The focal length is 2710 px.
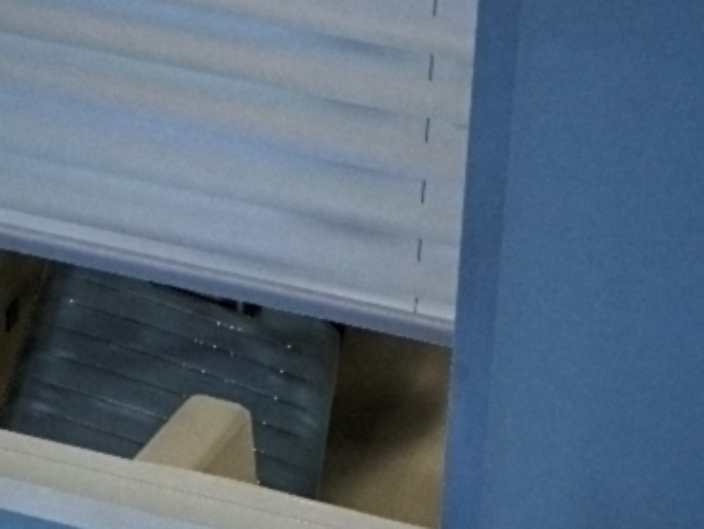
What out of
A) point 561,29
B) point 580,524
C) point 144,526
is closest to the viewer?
point 561,29

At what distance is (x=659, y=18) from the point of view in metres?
2.33

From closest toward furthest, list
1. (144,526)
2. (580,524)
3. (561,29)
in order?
1. (561,29)
2. (580,524)
3. (144,526)

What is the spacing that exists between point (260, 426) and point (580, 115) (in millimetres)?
1888

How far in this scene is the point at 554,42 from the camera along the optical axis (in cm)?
237.6

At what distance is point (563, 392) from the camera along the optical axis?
2.56 meters

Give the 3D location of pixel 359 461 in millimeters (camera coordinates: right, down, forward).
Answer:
(13, 340, 4693)

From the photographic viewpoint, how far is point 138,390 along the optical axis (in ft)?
13.76

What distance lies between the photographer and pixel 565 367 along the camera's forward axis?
254.0 centimetres

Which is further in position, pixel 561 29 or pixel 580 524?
pixel 580 524

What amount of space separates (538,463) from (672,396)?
162mm

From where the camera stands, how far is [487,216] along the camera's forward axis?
8.313 ft

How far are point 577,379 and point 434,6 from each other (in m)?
0.38

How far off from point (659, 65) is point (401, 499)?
7.641 feet

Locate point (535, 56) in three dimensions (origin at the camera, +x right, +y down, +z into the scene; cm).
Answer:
(16.1, -18.3, 238.8)

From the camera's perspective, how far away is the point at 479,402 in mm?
2641

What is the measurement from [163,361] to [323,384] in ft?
0.89

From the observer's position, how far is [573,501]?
2614 mm

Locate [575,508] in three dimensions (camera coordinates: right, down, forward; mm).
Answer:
(216, 236, 2617)

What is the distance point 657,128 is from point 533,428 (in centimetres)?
35.5

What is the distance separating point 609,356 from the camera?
2518 mm
